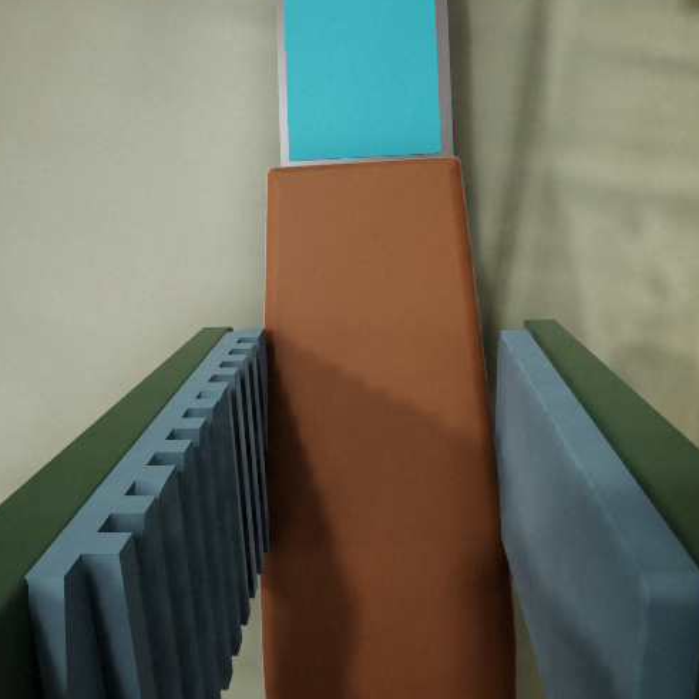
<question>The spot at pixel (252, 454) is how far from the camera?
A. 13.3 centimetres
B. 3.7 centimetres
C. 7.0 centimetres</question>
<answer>C. 7.0 centimetres</answer>
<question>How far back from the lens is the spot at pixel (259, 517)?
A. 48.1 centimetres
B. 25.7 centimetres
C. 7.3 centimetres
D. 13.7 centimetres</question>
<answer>C. 7.3 centimetres</answer>
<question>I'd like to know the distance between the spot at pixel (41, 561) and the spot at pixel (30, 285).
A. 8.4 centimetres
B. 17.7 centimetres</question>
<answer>A. 8.4 centimetres</answer>
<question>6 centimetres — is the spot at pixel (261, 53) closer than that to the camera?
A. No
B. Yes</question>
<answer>A. No</answer>
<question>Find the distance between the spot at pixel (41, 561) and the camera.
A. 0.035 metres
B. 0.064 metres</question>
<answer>A. 0.035 metres</answer>
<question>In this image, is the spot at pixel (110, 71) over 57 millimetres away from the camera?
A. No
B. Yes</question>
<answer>B. Yes</answer>
